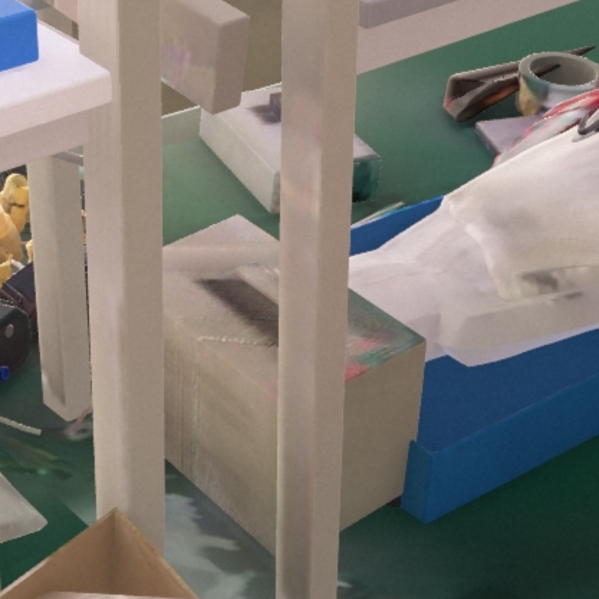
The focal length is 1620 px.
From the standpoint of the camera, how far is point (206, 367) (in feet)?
3.949

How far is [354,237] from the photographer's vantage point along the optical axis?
152.0 centimetres

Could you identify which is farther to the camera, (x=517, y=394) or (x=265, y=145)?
(x=265, y=145)

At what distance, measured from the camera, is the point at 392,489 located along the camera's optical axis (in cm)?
125.5

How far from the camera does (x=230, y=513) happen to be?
4.071ft

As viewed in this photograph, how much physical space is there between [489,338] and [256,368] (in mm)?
230

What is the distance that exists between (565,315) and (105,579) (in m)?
0.518

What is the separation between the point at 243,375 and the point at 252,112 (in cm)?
65.7

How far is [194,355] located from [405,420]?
6.58 inches

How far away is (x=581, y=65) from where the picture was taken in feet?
6.279

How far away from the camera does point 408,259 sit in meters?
1.471

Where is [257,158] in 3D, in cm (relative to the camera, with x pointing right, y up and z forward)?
(-4.3, 14.6, 168.4)

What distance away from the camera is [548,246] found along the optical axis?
140.3cm

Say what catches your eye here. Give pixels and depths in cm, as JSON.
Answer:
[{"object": "white bags", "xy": [479, 305], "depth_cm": 134.3}]

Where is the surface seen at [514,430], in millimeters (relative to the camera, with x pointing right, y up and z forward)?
(170, -103, 1283)

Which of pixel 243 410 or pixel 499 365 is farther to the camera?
pixel 499 365

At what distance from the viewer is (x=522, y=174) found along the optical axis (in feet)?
5.099

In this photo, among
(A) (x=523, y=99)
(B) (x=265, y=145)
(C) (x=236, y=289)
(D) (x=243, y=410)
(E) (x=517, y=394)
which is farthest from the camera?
(A) (x=523, y=99)
